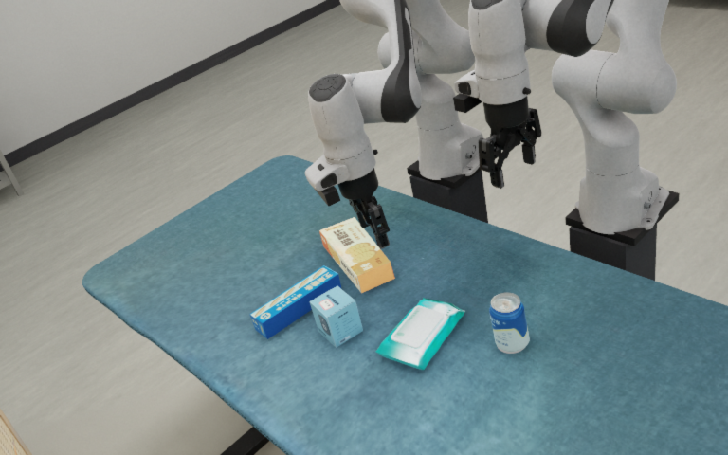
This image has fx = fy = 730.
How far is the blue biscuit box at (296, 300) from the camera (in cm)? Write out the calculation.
Physical size ~ 21.7 cm
Edge pixels: (255, 329), (337, 273)
Apparent size = sqrt((337 - 255)**2 + (329 - 273)**2) = 99 px
Depth = focal length * physical size / apparent size = 730 * 21.7 / 99 = 160.0 cm
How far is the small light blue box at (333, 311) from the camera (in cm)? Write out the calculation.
Physical size ~ 10.7 cm
Edge pixels: (323, 293), (349, 338)
Apparent size = sqrt((349 - 323)**2 + (338 - 293)**2) = 52 px
Depth = focal length * physical size / apparent size = 730 * 10.7 / 52 = 150.2 cm
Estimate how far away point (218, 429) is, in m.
2.379
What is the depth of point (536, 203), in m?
3.092
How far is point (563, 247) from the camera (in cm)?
280.8
